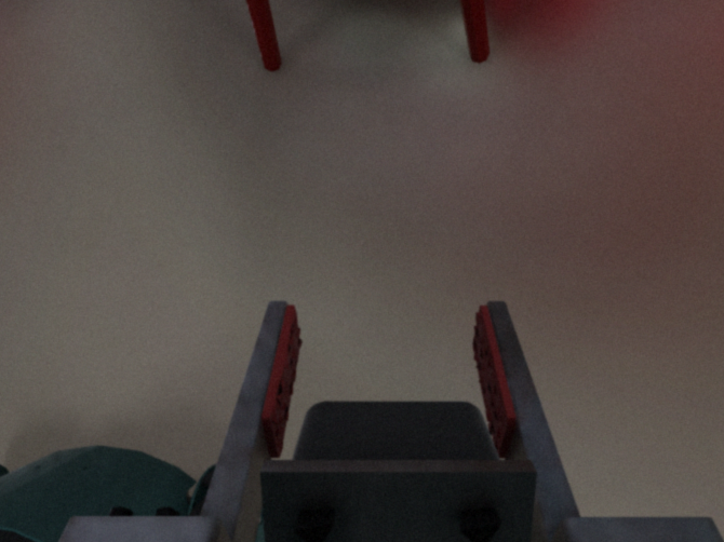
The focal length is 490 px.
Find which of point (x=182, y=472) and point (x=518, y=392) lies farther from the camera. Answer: point (x=182, y=472)
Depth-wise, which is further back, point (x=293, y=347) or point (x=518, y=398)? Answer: point (x=293, y=347)
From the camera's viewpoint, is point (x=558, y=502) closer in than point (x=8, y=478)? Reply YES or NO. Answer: YES
